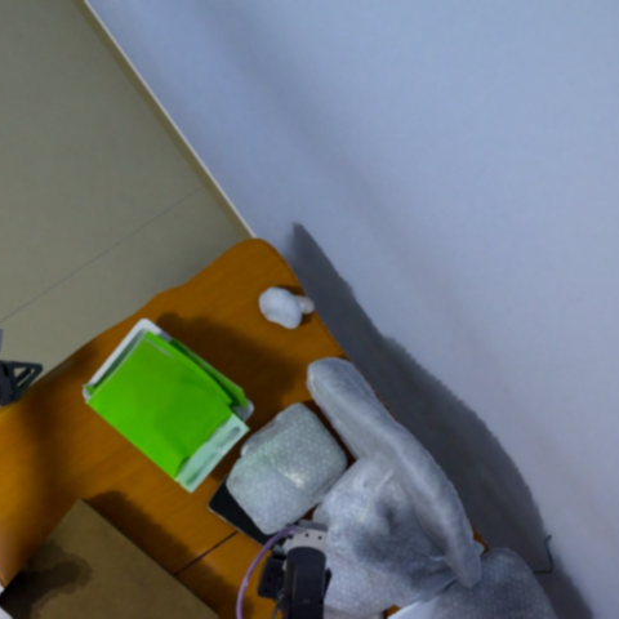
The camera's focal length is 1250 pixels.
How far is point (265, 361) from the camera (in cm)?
232.0
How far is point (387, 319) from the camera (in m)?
2.348
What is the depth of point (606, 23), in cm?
106.5
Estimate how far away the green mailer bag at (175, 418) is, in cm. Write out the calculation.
Actual size ~ 24.4 cm
Opposite edges: (116, 367), (221, 458)
Size in the image = sqrt((221 - 116)**2 + (458 - 367)**2) = 139 px
Depth = focal length * actual size / size in the image = 1250 * 24.4 / 139 = 219.4 cm
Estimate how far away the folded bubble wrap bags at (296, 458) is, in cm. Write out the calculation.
Actual size ~ 19.9 cm
Opposite edges: (241, 505), (328, 433)
Size in the image = sqrt((328 - 241)**2 + (505 - 433)**2) = 113 px
Depth = focal length * actual size / size in the image = 1250 * 19.9 / 113 = 220.1 cm
